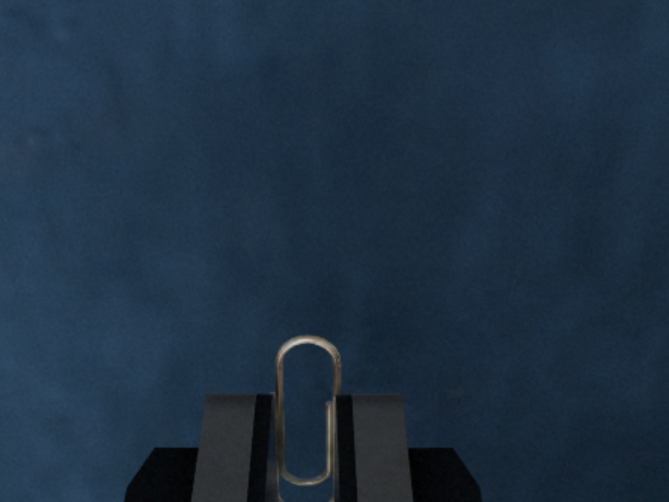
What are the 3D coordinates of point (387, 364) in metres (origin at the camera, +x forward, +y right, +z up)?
(0.190, 0.010, -0.020)

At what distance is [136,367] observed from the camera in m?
0.190

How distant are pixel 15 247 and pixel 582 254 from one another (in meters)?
0.094

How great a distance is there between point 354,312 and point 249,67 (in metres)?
0.050

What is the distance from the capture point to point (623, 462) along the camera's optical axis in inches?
8.13

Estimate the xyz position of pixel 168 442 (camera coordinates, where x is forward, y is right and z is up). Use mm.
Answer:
(203, -32, -37)

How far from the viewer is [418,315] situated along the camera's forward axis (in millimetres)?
182

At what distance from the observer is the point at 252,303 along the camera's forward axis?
181 mm

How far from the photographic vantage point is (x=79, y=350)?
18.7 cm

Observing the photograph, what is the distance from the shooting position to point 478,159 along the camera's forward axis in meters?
0.162

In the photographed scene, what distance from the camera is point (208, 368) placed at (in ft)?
0.624

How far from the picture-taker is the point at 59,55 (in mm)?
151

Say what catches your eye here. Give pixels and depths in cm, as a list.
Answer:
- silver paper clip (279, 355): 10.4 cm

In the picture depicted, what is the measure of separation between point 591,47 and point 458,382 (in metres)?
0.069

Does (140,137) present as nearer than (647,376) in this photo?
Yes

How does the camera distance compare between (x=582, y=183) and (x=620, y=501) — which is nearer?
(x=582, y=183)

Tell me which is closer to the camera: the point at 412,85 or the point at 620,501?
the point at 412,85

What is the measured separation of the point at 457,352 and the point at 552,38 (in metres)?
0.062
